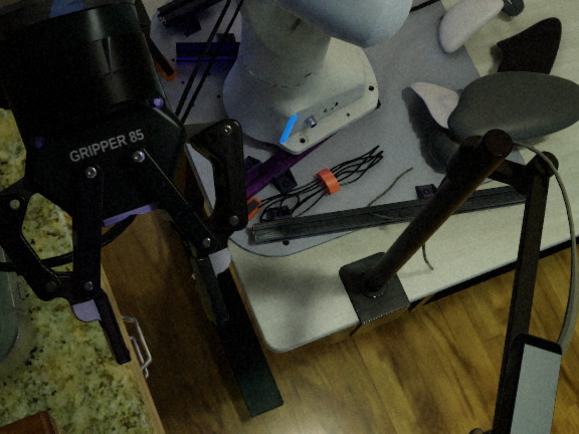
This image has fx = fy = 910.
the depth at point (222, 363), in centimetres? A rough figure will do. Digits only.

208

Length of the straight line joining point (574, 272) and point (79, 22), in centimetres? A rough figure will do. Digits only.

50

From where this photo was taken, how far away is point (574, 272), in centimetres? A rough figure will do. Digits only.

77

